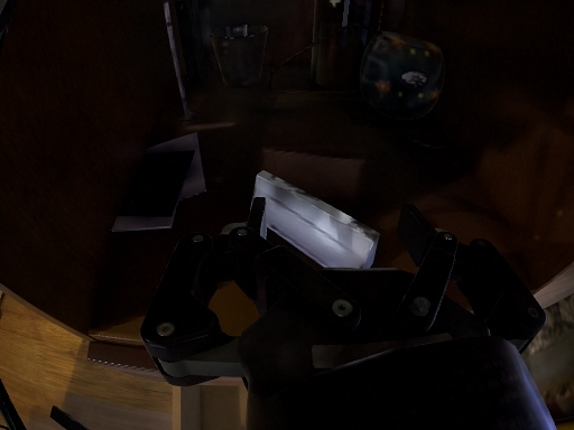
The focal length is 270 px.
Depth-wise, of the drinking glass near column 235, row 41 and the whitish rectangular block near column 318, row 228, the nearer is the whitish rectangular block.
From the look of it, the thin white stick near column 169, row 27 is 20.0 centimeters from the camera.
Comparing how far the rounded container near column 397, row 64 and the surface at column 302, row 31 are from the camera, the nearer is the rounded container near column 397, row 64.
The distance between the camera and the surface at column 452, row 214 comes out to 20.2 centimeters.
